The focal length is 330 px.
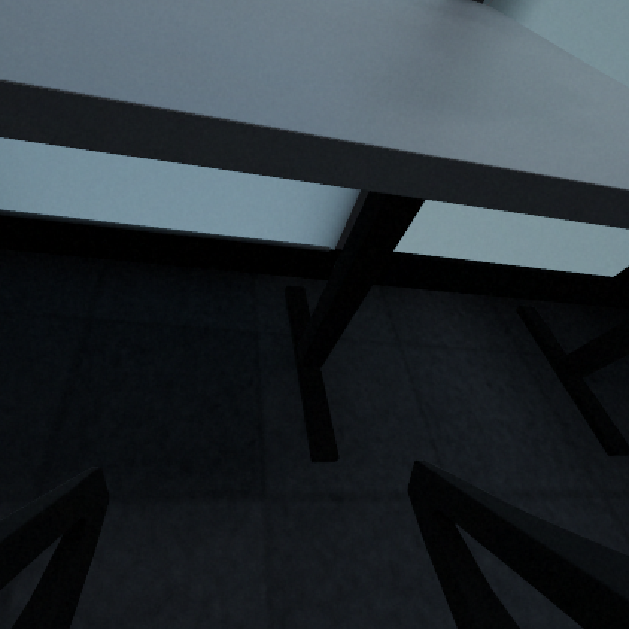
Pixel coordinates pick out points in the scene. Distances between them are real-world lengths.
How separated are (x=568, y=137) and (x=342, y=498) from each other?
755 millimetres

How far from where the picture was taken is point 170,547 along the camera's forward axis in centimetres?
57.3

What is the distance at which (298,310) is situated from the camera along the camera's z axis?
1.121 metres

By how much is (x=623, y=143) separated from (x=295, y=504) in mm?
759

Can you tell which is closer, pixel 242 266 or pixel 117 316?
pixel 117 316

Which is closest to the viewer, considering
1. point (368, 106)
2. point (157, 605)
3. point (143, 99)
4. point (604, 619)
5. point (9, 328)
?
point (604, 619)

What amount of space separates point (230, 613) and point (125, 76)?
802 millimetres

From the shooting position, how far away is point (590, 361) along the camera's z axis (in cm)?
126.2

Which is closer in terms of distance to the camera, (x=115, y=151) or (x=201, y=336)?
(x=115, y=151)

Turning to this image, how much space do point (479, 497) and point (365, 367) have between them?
1022mm

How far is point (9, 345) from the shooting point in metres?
0.741

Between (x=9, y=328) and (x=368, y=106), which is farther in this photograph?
(x=9, y=328)

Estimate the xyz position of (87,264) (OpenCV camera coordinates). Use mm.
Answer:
(-759, -154, 1004)

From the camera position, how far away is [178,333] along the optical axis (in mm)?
940

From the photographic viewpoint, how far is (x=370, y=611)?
0.628 meters

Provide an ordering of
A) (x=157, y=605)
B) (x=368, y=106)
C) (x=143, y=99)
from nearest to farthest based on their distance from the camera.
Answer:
1. (x=143, y=99)
2. (x=368, y=106)
3. (x=157, y=605)

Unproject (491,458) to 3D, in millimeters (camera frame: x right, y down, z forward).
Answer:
(492, 438, 1003)

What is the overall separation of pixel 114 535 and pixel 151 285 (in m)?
0.739

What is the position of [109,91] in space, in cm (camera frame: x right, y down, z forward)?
(-10.2, -10.4, 16.3)

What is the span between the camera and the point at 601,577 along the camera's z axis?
0.054 meters

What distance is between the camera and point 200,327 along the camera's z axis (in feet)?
3.222

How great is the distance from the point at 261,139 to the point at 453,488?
0.597 feet

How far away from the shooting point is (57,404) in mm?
683
